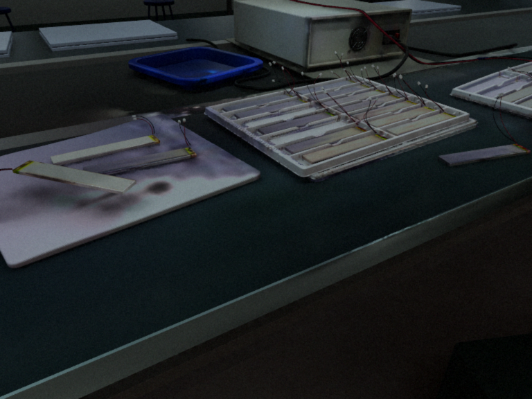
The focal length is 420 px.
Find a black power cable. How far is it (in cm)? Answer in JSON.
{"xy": [267, 89], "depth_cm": 79.3}
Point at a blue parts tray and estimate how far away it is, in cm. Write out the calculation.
Pixel: (208, 60)
Endpoints: (148, 77), (253, 57)
Size in pixels = √((253 - 148)² + (77 - 57)²) = 107 px
True size ≈ 23.3 cm
Distance = focal length × true size / size in pixels = 420 × 23.3 / 107 = 91.5 cm
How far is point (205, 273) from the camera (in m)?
0.346
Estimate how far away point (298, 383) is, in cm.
109.7
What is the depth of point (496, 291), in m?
1.392
